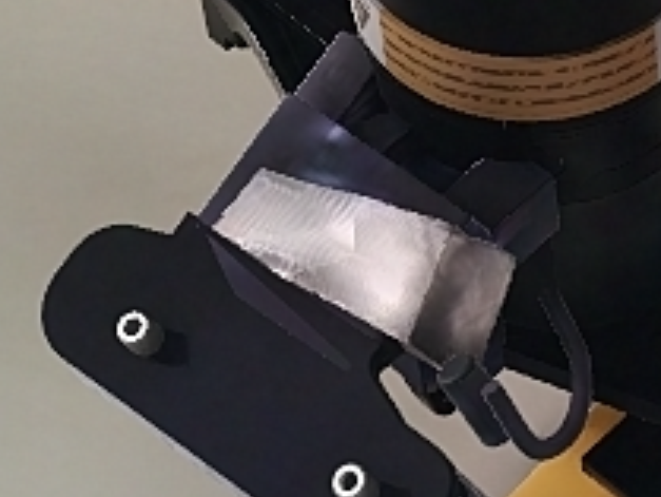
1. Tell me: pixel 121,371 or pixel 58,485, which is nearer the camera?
pixel 121,371
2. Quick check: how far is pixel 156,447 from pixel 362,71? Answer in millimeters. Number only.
177
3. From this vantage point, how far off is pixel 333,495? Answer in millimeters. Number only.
527
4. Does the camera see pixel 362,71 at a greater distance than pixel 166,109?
No
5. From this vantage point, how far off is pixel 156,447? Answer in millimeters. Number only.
716
